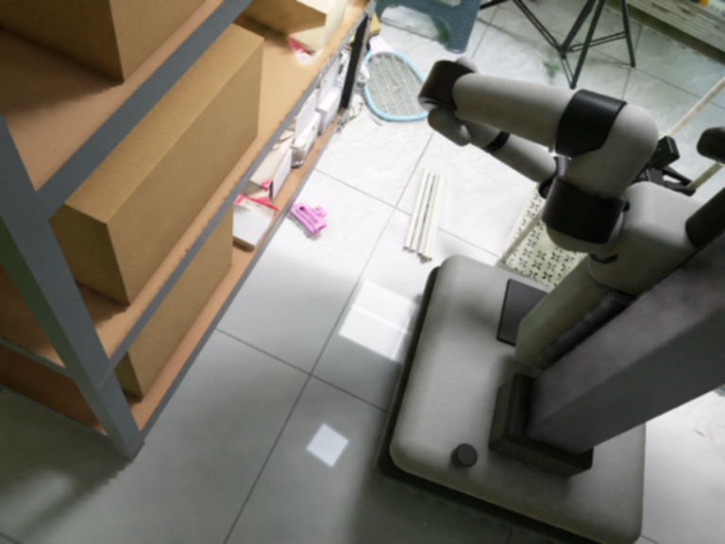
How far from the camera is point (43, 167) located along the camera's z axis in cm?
51.6

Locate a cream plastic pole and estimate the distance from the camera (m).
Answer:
(428, 246), 1.469 m

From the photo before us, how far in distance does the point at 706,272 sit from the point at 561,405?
0.322 meters

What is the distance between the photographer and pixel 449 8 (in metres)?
1.792

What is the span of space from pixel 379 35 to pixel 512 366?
1.141m

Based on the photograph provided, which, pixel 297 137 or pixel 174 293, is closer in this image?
pixel 174 293

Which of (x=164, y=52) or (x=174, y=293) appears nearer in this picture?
(x=164, y=52)

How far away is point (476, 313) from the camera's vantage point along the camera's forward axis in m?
1.204

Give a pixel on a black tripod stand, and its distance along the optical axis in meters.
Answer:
[573, 33], 1.796 meters

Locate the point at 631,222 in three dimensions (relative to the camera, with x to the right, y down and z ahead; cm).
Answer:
(34.8, -6.4, 77.7)

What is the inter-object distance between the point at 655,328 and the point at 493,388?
45.5 cm

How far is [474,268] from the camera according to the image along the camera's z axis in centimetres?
125.7

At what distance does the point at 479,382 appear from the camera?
112.9 centimetres

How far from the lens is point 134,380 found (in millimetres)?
1028

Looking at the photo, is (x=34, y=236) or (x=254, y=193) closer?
(x=34, y=236)

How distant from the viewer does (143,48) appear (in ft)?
1.919

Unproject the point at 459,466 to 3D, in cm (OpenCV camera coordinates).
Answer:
(16.5, 33.1, 102.3)

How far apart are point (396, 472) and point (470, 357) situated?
255 mm

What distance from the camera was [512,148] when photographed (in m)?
0.983
